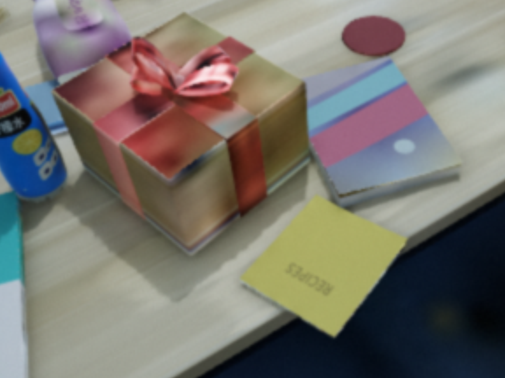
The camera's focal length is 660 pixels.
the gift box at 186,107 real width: 23.1 cm.
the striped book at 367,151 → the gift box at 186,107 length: 22.0 cm.
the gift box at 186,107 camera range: 68.4 cm.
